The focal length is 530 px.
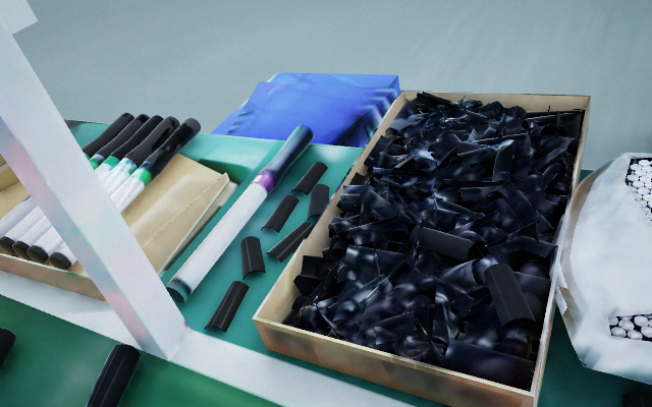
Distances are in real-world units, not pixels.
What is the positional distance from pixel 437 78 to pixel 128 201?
198.8 cm

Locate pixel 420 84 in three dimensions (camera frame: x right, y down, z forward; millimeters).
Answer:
(440, -554, 2476)

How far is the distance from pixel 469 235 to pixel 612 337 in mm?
160

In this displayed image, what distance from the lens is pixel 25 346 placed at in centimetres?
60.2

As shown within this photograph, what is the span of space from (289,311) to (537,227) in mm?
257

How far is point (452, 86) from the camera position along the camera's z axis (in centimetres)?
239.1

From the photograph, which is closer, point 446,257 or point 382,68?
point 446,257

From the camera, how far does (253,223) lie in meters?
0.68

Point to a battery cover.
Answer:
(256, 264)

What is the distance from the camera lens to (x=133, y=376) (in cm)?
53.2

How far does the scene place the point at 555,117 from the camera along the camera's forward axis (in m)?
0.64

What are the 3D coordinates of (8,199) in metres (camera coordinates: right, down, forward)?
(-0.522, -0.006, 0.873)

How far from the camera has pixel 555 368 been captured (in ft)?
1.43

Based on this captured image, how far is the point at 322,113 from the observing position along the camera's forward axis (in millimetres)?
901

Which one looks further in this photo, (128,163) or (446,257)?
(128,163)

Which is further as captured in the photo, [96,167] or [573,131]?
[96,167]

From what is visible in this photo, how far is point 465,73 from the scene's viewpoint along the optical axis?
2.46m

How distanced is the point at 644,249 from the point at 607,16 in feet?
8.48

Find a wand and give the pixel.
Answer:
[294, 148]
